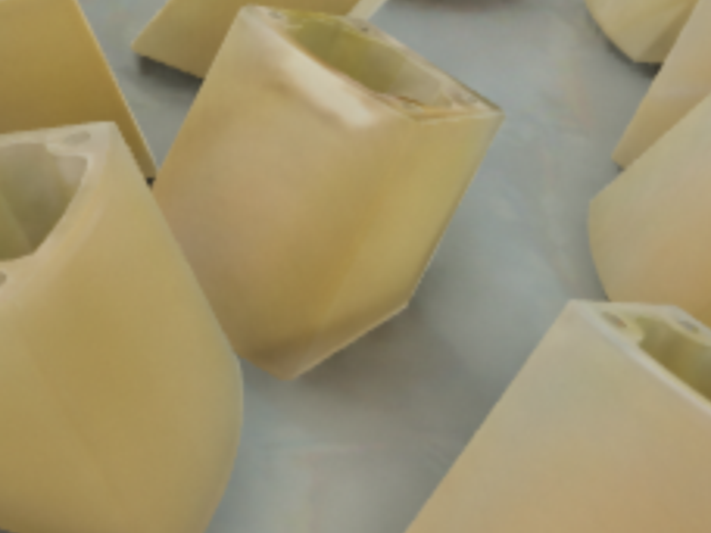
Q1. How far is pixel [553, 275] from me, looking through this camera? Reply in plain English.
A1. 20 centimetres from the camera.

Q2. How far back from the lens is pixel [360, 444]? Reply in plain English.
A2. Depth: 16 centimetres.

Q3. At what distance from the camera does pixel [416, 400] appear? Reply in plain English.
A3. 17 centimetres or so.

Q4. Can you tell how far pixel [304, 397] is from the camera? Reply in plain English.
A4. Close to 17 centimetres.

